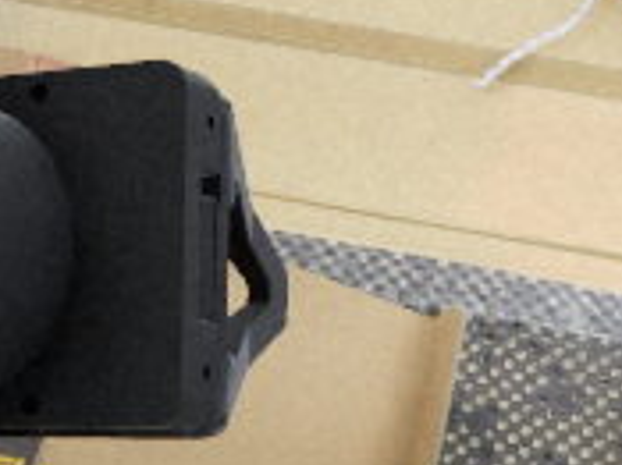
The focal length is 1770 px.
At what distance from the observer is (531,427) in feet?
2.002

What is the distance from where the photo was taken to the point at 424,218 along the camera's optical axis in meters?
0.683

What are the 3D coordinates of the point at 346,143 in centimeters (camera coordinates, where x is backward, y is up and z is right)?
(-71.6, 3.5, 1.4)

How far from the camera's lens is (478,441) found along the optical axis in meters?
0.604

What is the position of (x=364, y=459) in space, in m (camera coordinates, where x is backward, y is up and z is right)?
(-0.503, -0.065, 0.015)

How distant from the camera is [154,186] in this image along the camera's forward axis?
0.312 metres

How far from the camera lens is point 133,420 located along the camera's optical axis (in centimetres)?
30.7

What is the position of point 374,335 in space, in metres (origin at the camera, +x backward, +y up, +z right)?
(-0.533, -0.031, 0.019)

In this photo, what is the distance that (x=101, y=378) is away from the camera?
1.021ft

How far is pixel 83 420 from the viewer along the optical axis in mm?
312

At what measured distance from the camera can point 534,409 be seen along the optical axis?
616 mm

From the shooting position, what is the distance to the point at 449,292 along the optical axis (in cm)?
65.2
